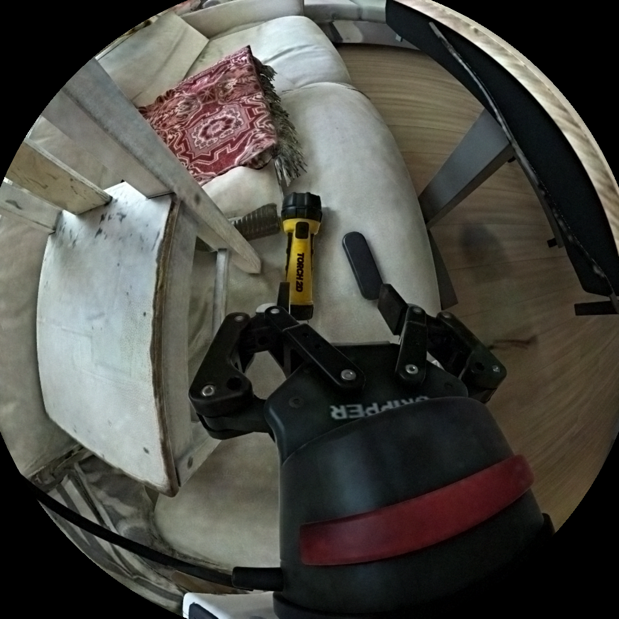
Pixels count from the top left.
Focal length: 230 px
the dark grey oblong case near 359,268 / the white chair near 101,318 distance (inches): 13.0
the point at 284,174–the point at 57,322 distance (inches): 16.1
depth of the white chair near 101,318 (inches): 5.5
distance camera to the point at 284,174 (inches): 14.0
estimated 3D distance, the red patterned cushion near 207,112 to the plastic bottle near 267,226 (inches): 12.6
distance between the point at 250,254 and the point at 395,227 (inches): 9.7
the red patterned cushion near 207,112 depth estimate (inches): 12.8
